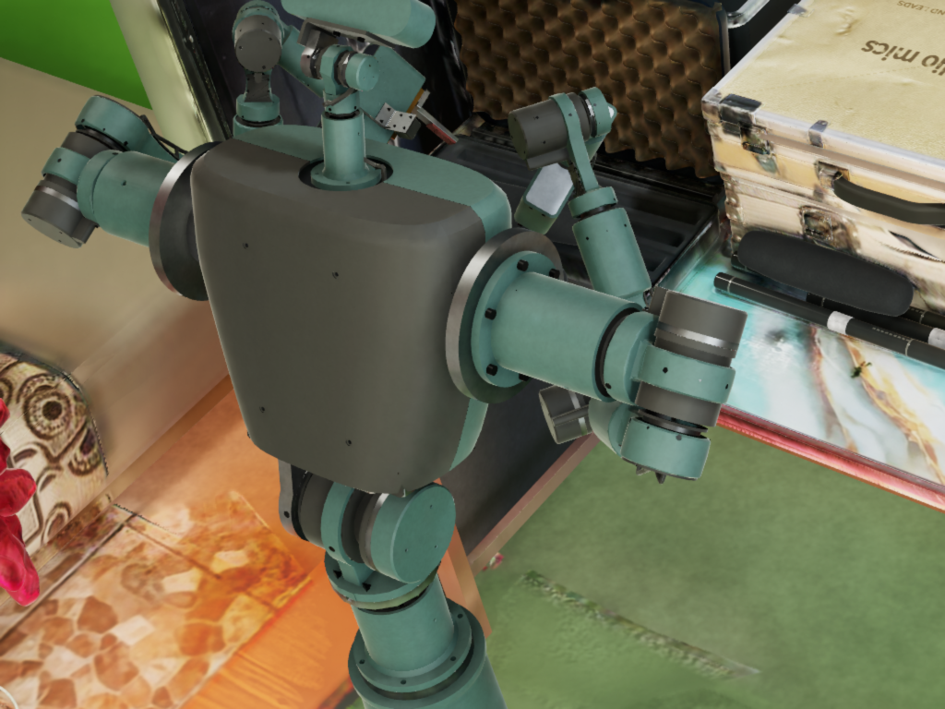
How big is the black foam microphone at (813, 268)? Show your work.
Physical size ≈ 22.4 cm
Opposite edges: (739, 243), (911, 301)
Apparent size = √((911 − 739)² + (301 − 243)²) = 182 px
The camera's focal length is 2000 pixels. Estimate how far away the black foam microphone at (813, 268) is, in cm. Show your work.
Distance = focal length × physical size / apparent size = 2000 × 22.4 / 182 = 246.2 cm
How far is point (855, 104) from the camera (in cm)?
223.1
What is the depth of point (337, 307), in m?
1.878
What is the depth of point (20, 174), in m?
3.761
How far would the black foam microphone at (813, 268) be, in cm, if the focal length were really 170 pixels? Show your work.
Distance = focal length × physical size / apparent size = 170 × 22.4 / 182 = 20.9 cm
